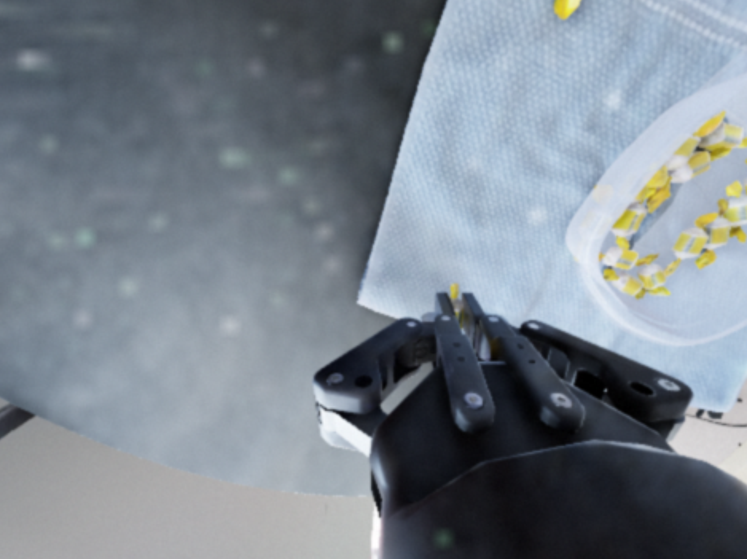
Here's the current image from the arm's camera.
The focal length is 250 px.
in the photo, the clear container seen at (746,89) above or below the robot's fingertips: above
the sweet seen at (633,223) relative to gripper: right 14.4 cm, then up 5.0 cm, then forward 4.3 cm
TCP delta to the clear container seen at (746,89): right 17.8 cm, then up 13.2 cm, then forward 3.3 cm
